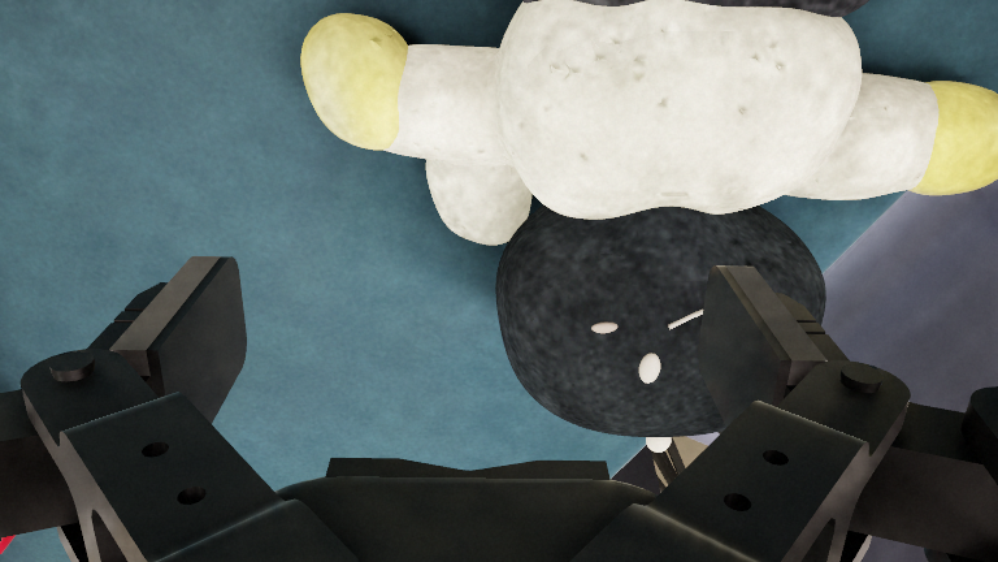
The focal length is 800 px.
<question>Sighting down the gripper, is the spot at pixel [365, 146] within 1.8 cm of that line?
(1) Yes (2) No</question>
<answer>2</answer>
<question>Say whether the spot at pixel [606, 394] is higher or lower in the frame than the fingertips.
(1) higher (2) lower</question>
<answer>2</answer>
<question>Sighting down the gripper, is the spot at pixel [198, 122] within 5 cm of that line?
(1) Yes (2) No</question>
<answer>2</answer>
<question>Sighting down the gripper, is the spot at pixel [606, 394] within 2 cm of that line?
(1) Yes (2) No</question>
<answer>2</answer>
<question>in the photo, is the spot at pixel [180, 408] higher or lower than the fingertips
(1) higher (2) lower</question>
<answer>2</answer>
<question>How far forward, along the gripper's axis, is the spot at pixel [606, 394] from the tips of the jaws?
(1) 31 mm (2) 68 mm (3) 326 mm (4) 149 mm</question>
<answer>1</answer>
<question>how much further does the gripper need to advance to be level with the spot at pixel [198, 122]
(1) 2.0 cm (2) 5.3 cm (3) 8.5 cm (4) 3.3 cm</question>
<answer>3</answer>
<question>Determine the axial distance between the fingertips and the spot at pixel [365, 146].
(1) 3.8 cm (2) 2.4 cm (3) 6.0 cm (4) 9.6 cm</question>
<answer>3</answer>
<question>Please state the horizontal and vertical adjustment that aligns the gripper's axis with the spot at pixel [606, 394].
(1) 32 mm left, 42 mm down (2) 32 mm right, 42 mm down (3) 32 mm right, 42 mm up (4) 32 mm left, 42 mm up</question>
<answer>2</answer>
